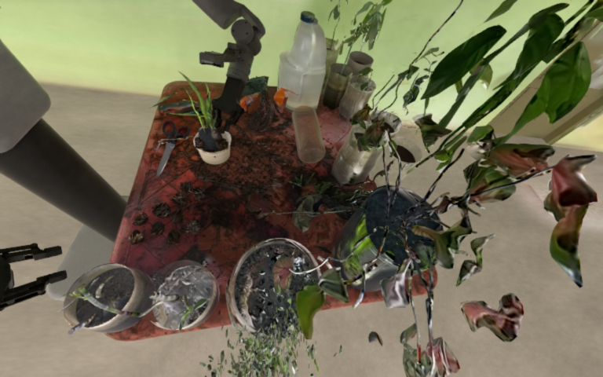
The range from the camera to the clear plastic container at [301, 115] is 0.72 metres.
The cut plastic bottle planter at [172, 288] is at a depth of 0.40 metres.
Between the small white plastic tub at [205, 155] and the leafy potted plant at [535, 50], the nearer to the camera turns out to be the leafy potted plant.
